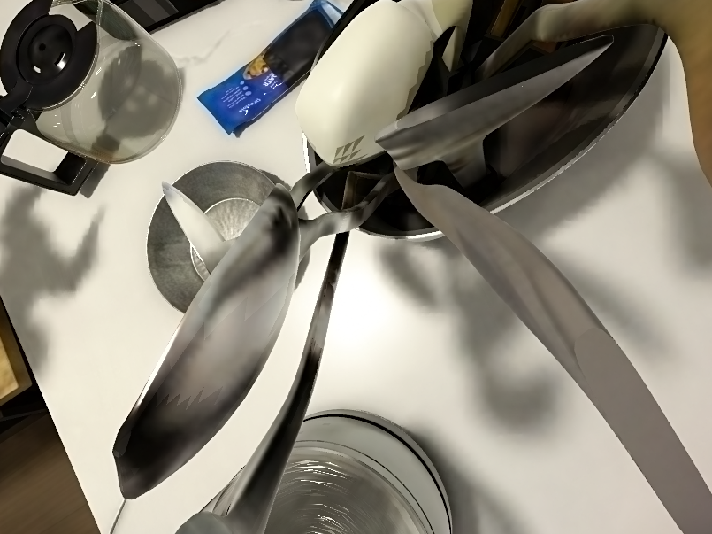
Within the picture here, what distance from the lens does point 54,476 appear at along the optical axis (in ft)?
4.773

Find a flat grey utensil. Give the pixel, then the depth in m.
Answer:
(483, 240), 0.107 m

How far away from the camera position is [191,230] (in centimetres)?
14.0

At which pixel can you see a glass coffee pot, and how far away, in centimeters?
[60,73], 32.7 centimeters

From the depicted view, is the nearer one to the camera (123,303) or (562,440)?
(562,440)

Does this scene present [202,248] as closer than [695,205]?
Yes

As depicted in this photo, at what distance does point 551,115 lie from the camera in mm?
339

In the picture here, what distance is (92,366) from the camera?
411mm

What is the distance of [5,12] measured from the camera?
473 millimetres

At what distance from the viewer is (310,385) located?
0.137 m

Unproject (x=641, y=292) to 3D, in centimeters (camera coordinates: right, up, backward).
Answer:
(19.8, -1.8, -32.4)

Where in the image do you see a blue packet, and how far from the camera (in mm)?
(282, 52), 383 mm

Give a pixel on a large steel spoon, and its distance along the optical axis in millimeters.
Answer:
(259,285), 80 millimeters

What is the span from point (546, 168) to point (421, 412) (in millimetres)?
204

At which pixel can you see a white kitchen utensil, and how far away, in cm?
[337, 96], 17.3 cm

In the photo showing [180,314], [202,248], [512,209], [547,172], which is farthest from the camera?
[180,314]

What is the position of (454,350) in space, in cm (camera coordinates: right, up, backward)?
(7.4, -6.3, -34.6)

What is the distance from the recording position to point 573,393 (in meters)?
0.327

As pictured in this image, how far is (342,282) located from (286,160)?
0.389 ft

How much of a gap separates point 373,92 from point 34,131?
31.4 cm

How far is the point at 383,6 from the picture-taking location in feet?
0.594
